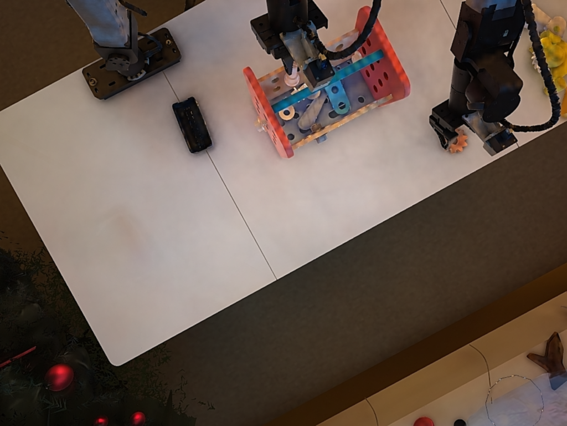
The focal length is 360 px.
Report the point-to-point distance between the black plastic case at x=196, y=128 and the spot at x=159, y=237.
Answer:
24.5 cm
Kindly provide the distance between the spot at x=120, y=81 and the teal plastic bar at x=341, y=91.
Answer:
45.8 cm
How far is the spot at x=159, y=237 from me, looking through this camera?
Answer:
77.0 cm
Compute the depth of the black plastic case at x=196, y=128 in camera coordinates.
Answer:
76.8 cm
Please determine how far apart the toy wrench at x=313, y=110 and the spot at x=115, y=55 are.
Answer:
38.1 cm
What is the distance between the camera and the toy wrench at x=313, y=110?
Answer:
75.1 cm
